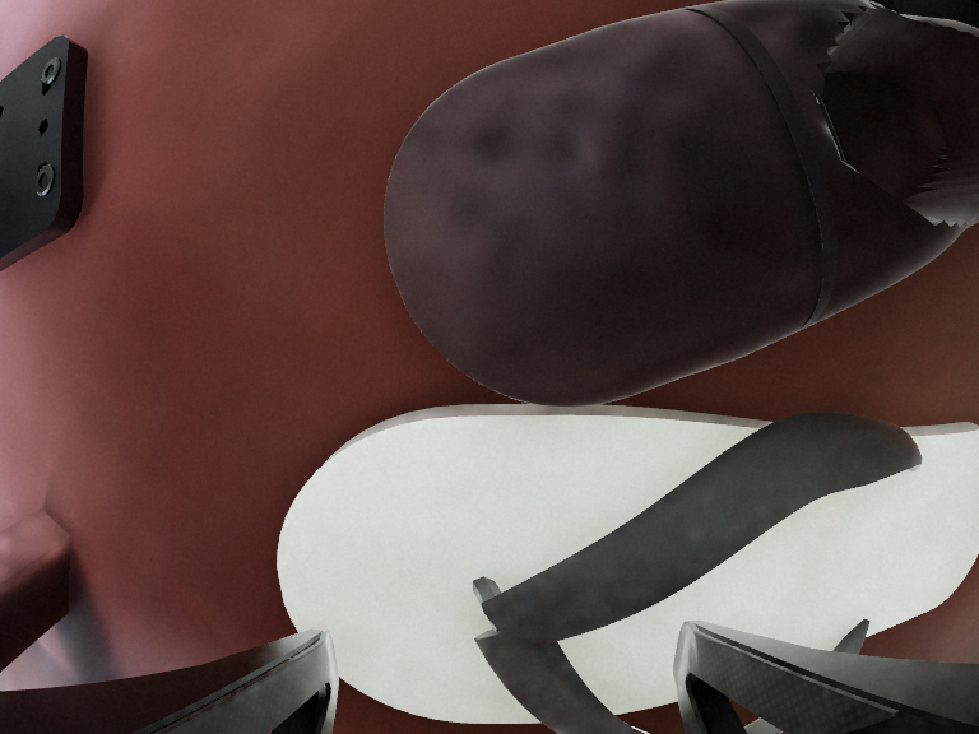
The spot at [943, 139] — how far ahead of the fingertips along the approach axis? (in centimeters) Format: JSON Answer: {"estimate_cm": 1}
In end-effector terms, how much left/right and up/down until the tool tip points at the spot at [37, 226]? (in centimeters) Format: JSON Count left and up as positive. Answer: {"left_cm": 14, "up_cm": 10}
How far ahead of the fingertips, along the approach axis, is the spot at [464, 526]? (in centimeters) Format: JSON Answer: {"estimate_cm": 3}
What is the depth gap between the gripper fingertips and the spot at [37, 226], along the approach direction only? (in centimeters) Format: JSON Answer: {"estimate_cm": 2}
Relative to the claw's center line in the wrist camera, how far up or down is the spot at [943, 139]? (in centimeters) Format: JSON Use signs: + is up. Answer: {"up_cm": 13}
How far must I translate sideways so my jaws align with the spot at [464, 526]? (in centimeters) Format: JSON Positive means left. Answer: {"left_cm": 1}
